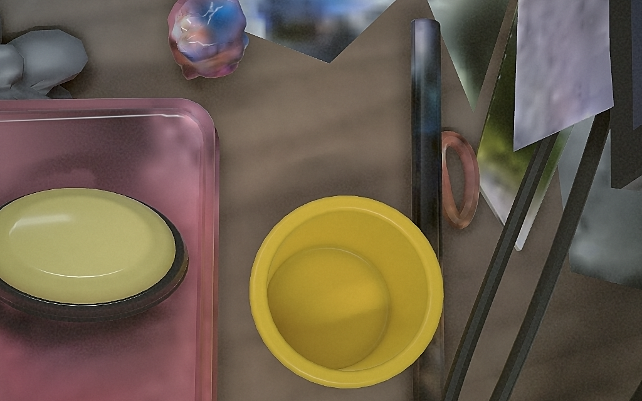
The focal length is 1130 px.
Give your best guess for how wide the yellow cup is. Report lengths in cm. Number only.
8.3
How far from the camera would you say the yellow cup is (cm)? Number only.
53.3
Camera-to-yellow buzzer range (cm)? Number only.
41.7
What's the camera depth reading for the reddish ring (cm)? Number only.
55.3
